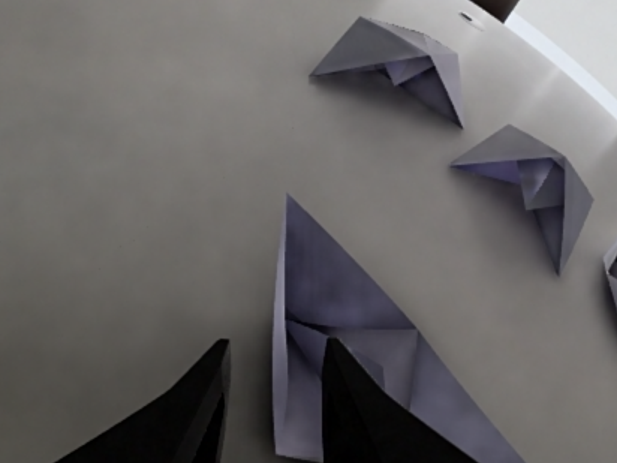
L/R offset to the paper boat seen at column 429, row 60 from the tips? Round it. right 13 cm
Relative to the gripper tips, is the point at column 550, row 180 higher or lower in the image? higher
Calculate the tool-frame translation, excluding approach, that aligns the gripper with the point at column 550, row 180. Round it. right 23 cm / down 2 cm
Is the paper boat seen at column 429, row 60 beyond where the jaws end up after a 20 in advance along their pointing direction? no
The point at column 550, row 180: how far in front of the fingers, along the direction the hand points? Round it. 22 cm
